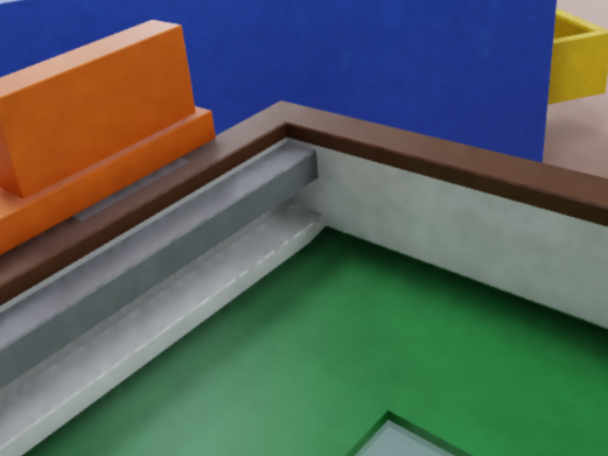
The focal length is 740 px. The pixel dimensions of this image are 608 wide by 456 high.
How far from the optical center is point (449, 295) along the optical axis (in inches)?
5.00

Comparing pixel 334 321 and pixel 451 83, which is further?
pixel 451 83

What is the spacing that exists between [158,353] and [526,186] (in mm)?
62

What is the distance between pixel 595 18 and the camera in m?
0.541

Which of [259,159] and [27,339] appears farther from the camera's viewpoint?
[259,159]

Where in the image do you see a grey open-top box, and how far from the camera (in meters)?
(125,207), 0.114 meters

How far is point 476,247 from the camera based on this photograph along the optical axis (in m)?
0.122

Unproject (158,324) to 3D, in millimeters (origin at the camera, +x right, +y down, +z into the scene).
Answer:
(-23, 15, 117)

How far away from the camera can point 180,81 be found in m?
0.124

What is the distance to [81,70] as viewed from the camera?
10.8 centimetres

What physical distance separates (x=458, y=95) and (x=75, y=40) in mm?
155

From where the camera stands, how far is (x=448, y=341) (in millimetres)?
118

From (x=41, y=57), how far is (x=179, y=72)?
0.503ft

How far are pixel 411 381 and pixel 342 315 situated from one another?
18mm

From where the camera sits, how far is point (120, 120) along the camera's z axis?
11.6cm

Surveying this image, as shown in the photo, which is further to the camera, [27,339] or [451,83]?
[451,83]

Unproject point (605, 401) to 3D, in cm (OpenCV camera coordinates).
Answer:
(4.1, 2.3, 10.5)

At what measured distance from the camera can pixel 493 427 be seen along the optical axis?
0.103 metres
